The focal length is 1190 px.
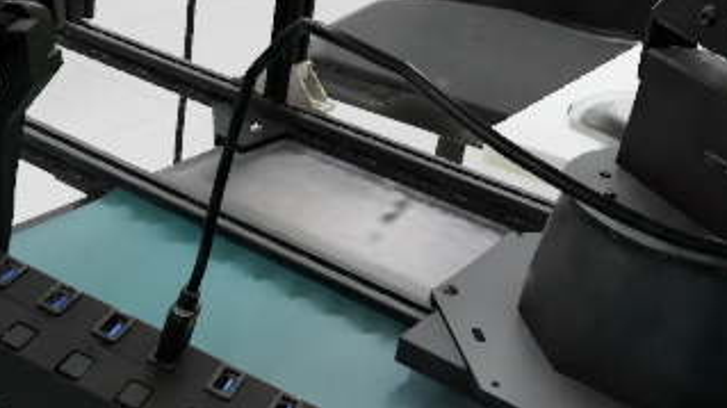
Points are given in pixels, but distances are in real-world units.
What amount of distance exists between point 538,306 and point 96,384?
25.7 cm

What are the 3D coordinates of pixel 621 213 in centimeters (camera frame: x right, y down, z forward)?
(5.4, 0.2, 25.5)

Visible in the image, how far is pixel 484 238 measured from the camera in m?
0.726

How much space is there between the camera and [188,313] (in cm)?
36.9

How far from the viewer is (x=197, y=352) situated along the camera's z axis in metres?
0.388

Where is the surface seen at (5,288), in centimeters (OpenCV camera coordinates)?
(-11.7, 2.8, 38.0)

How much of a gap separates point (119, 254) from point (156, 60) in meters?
0.269

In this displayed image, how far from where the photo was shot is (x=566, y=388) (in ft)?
1.723

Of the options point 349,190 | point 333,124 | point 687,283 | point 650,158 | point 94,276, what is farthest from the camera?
point 333,124

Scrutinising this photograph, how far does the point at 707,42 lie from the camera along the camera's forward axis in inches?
20.03

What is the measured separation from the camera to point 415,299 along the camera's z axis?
60.1 cm

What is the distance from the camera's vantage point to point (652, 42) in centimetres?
54.9

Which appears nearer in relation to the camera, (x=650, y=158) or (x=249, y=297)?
(x=650, y=158)

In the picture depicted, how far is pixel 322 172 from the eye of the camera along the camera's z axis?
2.541ft

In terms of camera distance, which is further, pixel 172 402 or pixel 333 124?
pixel 333 124

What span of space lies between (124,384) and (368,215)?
37.8 cm

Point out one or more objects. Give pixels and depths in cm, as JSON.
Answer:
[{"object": "black usb cable", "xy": [639, 224], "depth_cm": 25.5}]

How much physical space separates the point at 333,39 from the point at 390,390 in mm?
298
